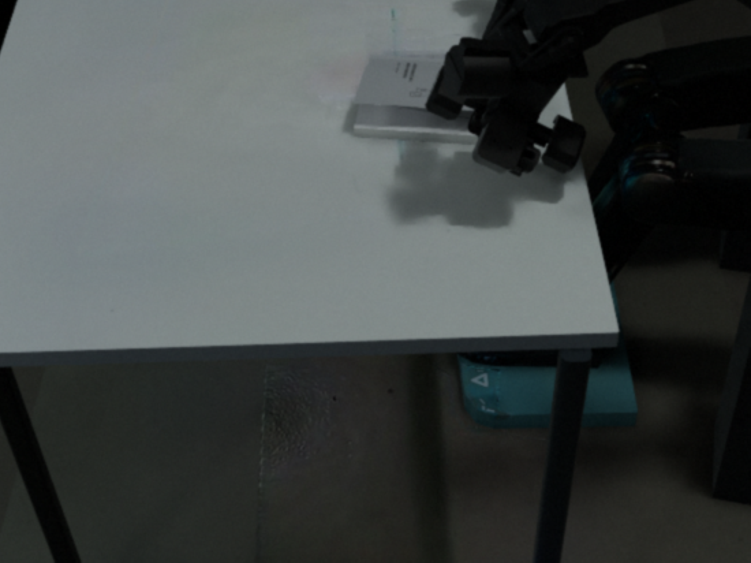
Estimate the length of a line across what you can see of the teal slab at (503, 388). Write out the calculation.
True size: about 11.1 cm
Endpoints: (498, 429), (506, 366)
Size in the image = sqrt((506 - 498)^2 + (429 - 366)^2) = 64 px
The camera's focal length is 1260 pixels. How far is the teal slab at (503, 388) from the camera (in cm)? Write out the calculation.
Depth = focal length * true size / size in the image = 1260 * 11.1 / 64 = 218.5 cm
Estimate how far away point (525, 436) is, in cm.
211.9
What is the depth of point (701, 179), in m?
1.79
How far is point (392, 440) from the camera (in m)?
2.13
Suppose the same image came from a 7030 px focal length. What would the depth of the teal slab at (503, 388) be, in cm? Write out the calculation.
Depth = focal length * true size / size in the image = 7030 * 11.1 / 64 = 1219.3 cm
